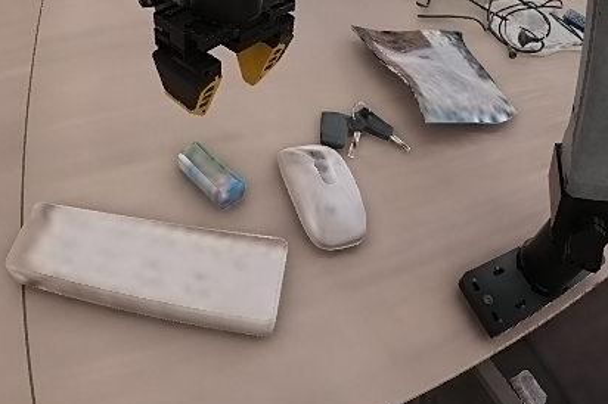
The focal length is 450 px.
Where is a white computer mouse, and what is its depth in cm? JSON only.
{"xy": [313, 193], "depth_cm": 42.9}
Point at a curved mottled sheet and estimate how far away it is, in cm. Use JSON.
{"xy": [433, 65], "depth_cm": 61.5}
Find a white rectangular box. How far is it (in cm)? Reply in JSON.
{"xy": [244, 282], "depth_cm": 36.5}
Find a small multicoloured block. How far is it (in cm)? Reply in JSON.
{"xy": [201, 159], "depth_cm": 46.3}
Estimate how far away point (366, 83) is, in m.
0.623
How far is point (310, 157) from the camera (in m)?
0.466
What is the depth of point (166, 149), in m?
0.501
